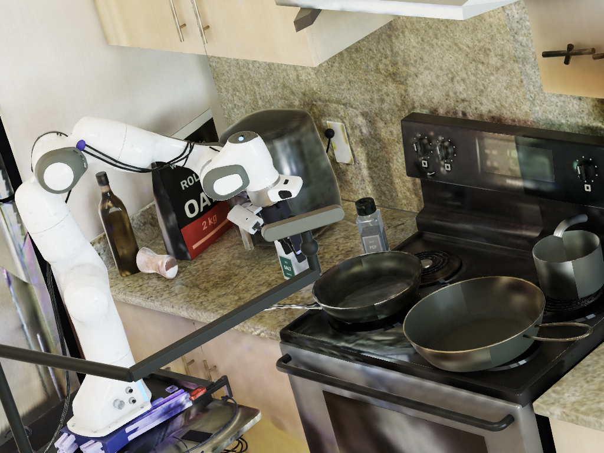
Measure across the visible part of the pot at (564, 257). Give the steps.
True span ≈ 19.1 cm
Edges: (560, 223), (578, 298)
Span in pixels = √((578 - 560)² + (298 - 223)²) = 77 px
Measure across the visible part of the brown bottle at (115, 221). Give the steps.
True span ≈ 26.7 cm
Edges: (104, 185), (133, 274)
Span in pixels = √((133 - 104)² + (274 - 185)²) = 94 px
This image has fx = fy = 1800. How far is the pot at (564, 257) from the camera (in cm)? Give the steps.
Depth = focal length · true span / span in pixels = 1800 · 19.1 / 77 = 446.5 cm
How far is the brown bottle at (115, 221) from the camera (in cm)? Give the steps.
Depth = focal length · true span / span in pixels = 1800 · 26.7 / 94 = 511.3 cm
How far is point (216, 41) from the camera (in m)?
4.642
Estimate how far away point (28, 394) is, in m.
5.245
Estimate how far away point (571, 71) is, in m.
3.837
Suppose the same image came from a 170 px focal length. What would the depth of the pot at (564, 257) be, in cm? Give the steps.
Depth = focal length · true span / span in pixels = 170 · 19.1 / 77 = 42.2 cm
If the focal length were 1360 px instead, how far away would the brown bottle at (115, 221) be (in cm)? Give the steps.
Depth = focal length · true span / span in pixels = 1360 · 26.7 / 94 = 386.3 cm
